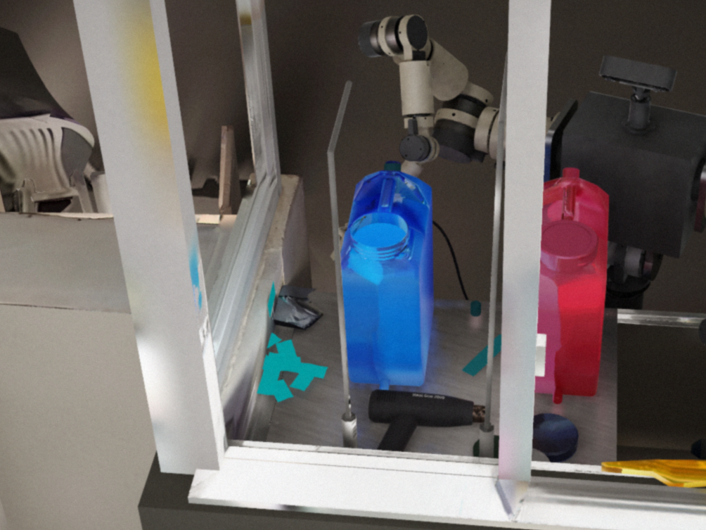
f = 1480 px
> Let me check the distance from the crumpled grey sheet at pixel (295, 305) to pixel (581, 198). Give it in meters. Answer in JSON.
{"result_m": 0.72}
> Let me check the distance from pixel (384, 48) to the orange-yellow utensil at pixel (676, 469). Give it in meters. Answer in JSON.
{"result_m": 1.11}
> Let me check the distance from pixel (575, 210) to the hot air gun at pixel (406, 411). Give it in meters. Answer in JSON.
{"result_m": 0.53}
